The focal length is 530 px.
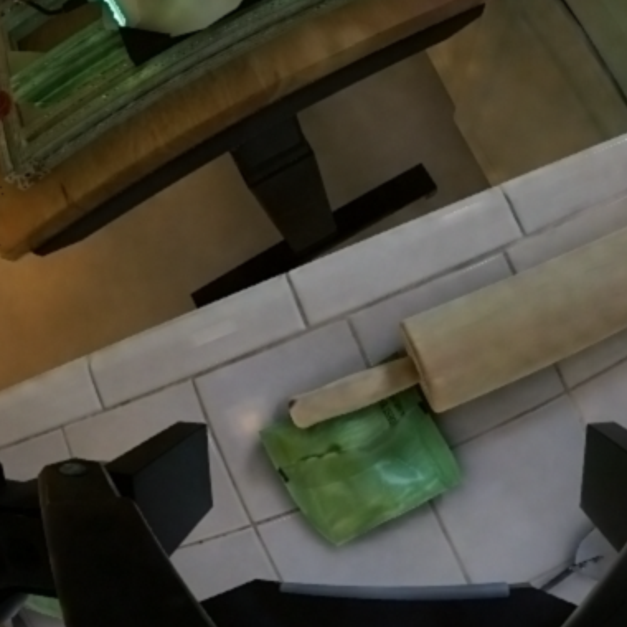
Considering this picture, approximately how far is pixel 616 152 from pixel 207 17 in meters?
0.366

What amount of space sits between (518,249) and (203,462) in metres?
0.276

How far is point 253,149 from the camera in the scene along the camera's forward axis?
2.125ft

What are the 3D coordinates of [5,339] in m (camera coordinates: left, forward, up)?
(0.890, 1.366, -0.100)

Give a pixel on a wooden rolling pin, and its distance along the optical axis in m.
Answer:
(507, 317), 0.270 m

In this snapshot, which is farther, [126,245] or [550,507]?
[126,245]

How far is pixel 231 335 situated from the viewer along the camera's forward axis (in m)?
0.346

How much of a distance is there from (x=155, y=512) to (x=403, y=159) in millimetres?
1287

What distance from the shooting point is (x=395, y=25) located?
459 millimetres

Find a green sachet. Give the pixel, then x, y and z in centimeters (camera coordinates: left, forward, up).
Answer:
(345, 482), at (-1.7, 31.0, -10.2)

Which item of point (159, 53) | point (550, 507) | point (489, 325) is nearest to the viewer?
point (489, 325)

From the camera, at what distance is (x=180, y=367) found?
348 millimetres

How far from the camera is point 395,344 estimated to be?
0.333 meters

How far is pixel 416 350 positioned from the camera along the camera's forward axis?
276mm

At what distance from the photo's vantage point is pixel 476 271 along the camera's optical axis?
0.331 m

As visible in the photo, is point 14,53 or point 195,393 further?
point 14,53

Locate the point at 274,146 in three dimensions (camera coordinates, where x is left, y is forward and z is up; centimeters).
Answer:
(5.4, 66.8, 21.6)

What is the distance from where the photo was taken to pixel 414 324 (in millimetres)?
287

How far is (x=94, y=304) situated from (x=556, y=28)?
4.053 feet
